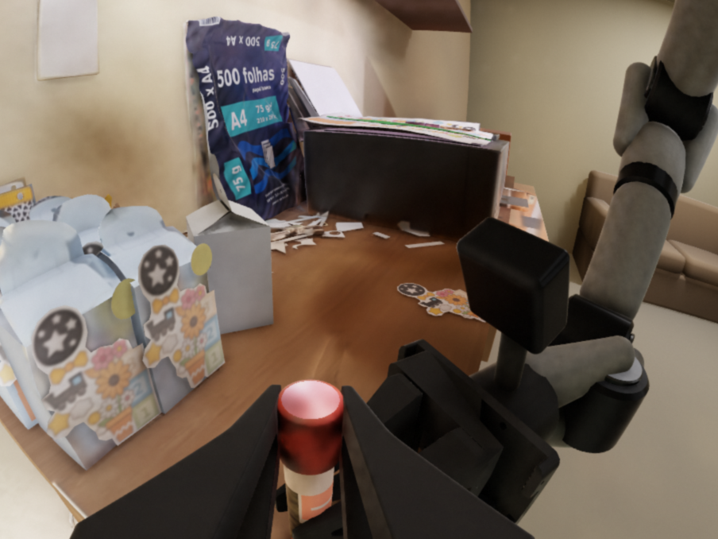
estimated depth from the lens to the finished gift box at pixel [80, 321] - 16cm
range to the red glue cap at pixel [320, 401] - 10cm
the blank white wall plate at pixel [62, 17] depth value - 28cm
